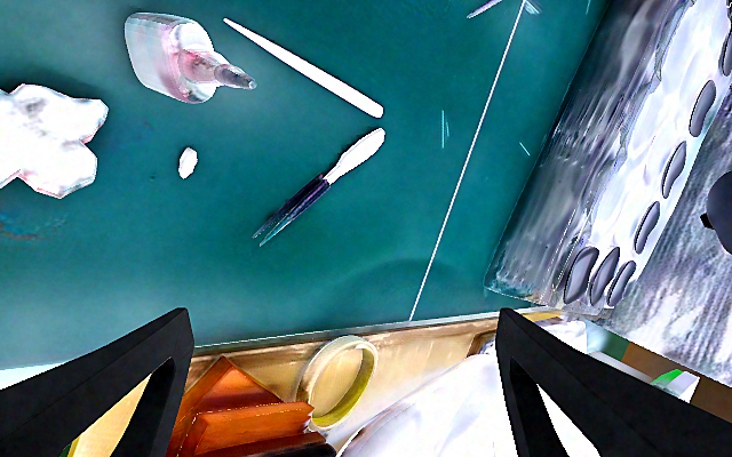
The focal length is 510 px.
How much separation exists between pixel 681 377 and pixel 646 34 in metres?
0.78

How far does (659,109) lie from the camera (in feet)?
2.04

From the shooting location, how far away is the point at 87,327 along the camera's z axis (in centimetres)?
28.9

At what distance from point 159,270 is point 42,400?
0.23m

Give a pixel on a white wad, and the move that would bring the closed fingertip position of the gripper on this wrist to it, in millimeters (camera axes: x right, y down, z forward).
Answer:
[33,126], offset (-139, -73, 74)

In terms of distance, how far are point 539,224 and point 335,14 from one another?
37.6 centimetres

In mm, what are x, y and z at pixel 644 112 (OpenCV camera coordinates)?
(324, -135, 588)

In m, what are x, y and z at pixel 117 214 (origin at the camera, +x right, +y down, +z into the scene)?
(-0.137, -0.008, 0.278)

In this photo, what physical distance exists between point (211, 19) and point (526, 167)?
0.43 meters

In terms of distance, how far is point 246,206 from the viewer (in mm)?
337

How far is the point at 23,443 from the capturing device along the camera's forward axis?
0.08 m

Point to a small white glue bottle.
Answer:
(185, 56)

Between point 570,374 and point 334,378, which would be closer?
point 570,374

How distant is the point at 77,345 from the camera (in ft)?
0.95

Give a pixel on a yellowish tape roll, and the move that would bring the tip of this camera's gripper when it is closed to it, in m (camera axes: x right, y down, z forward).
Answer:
[336,345], offset (-0.019, 0.073, 0.289)

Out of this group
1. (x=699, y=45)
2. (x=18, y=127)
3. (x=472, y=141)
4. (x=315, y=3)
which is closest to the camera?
(x=18, y=127)

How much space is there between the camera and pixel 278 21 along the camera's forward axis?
30.5 centimetres

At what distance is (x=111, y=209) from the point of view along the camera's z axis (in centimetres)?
27.5

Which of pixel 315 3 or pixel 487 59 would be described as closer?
pixel 315 3

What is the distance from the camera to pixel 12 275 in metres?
0.25
